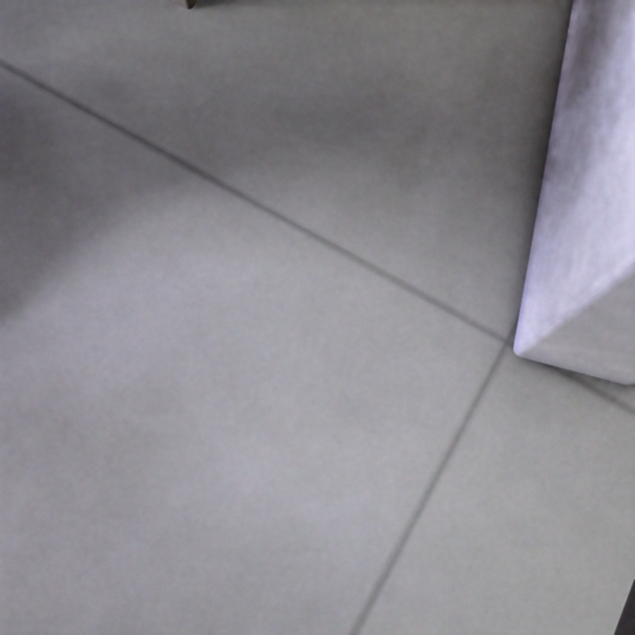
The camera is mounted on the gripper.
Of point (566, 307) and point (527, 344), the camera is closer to point (566, 307).
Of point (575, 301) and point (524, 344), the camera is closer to point (575, 301).
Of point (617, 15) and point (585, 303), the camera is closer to point (585, 303).
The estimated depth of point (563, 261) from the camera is 360 mm.
